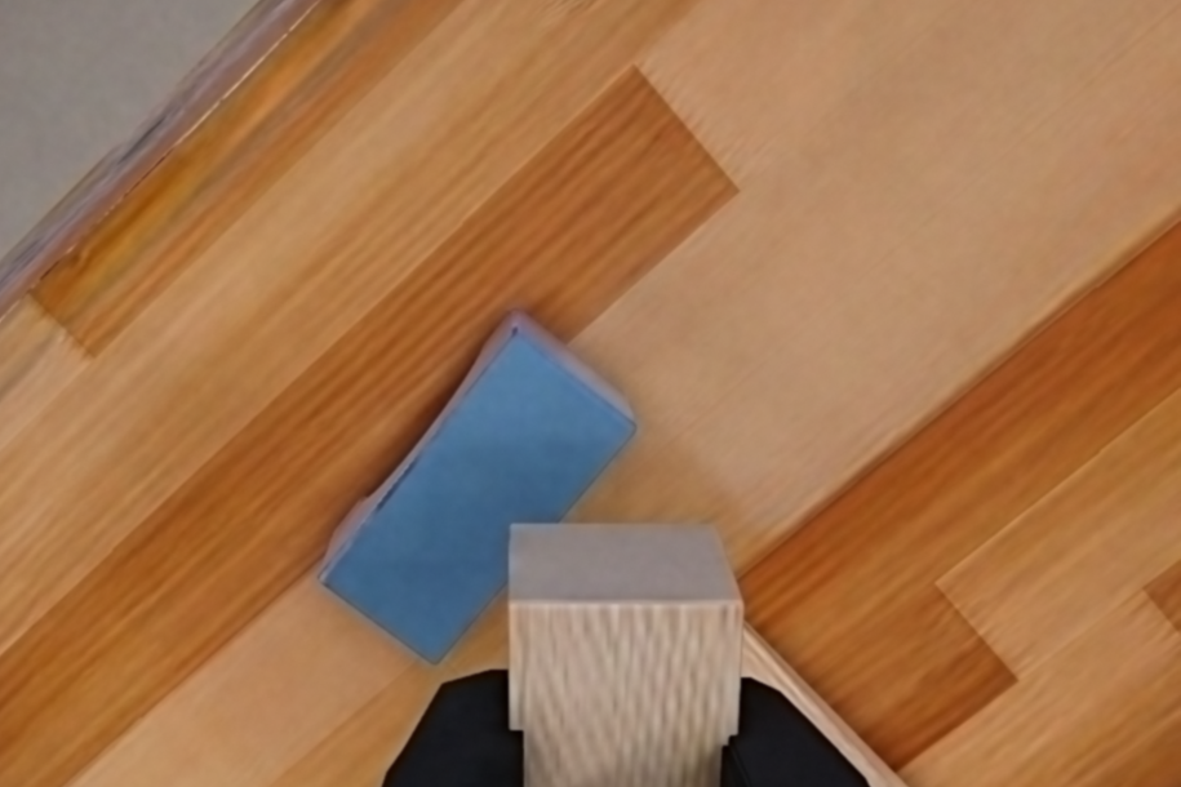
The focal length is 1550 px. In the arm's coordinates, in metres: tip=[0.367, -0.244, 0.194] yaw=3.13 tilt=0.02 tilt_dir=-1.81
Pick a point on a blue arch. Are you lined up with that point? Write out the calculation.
Blue arch: at (421, 515)
Where the gripper would land: (580, 515)
Gap right in the image ~ -0.031 m
Gap up in the image ~ 0.010 m
Image right, in the arm's axes = (cos(yaw), sin(yaw)) = (cos(3.13), sin(3.13)) = (-1.000, 0.012)
Image up, in the arm's axes = (-sin(yaw), cos(yaw)) = (-0.012, -1.000)
Move = gap right * image right + gap up * image up = -0.031 * (-1.000, 0.012) + 0.010 * (-0.012, -1.000) = (0.031, -0.010) m
New position = tip + move = (0.367, -0.244) + (0.031, -0.010) = (0.398, -0.254) m
Distance to move = sqrt(0.031**2 + (-0.010)**2) = 0.033 m
Lined up (within 0.02 m)? 0.033 >= 0.02, so no
